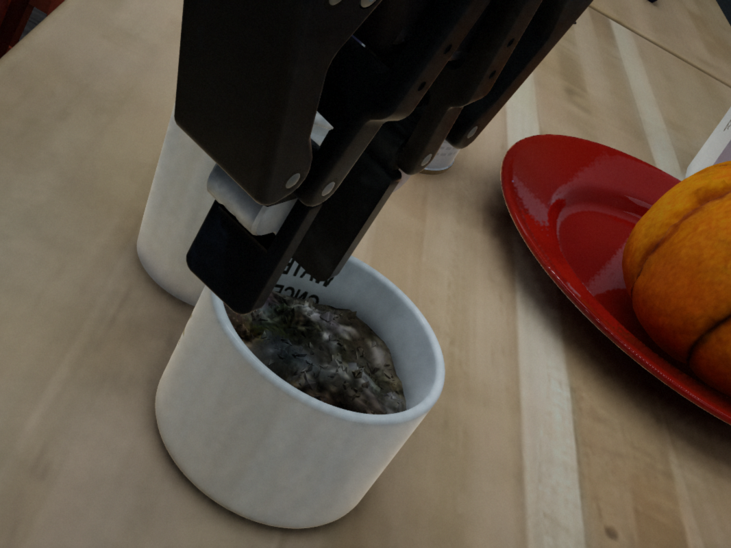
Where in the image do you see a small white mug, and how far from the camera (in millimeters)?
(302, 446), 286 millimeters

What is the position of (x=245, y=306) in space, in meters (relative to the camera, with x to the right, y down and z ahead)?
(-0.029, 0.008, 0.238)

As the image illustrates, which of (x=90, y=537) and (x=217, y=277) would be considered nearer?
(x=217, y=277)

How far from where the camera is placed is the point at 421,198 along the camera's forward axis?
0.525 m

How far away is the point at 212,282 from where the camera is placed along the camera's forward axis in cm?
24.1

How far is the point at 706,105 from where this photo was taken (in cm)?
94.9

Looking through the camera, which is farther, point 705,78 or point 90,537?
point 705,78

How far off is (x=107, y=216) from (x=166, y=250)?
0.041 meters

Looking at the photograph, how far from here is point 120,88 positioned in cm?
46.4

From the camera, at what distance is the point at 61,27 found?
1.576ft

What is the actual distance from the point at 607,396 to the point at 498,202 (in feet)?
0.481

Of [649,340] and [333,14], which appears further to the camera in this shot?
[649,340]

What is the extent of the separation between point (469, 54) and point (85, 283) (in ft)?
0.608

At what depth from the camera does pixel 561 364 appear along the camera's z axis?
467mm

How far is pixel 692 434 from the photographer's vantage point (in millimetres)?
476

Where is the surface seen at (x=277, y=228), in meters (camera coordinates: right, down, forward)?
(-0.020, -0.010, 0.224)

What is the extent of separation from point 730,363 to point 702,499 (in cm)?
6.6

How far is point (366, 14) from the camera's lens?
17.1cm
